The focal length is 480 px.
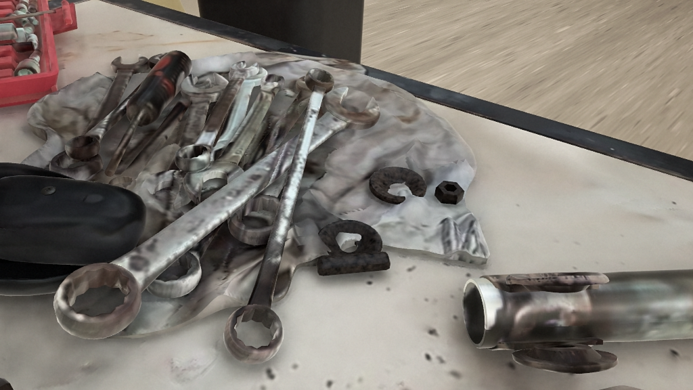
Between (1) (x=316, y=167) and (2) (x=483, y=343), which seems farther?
(1) (x=316, y=167)

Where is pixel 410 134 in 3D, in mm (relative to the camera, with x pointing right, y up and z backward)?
(42, 40, -317)

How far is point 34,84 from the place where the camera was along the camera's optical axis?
1.057 feet

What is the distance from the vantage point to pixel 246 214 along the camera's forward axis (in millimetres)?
247

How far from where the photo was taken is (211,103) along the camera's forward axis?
1.115 feet

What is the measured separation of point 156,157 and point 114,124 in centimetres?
4.6

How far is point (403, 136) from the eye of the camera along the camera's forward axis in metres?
0.31

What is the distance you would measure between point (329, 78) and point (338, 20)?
255mm

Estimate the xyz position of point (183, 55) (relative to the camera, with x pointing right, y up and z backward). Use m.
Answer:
(-0.121, 0.103, -0.356)

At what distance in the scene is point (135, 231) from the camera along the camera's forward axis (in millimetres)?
202

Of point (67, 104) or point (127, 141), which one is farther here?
point (67, 104)

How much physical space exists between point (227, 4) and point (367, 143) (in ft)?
1.12

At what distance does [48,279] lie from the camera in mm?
194

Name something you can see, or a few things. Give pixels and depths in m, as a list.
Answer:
- seat post (629, 305): 0.182 m
- thin shiny wrench (254, 312): 0.191 m
- long wrench (111, 98): 0.333 m
- large silver combination wrench (117, 274): 0.189 m
- dark clamp (340, 265): 0.215 m

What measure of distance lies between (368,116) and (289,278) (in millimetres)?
143

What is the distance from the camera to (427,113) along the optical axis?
0.33 meters

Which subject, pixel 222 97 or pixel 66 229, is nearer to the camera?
pixel 66 229

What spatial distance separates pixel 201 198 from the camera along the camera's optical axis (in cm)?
25.6
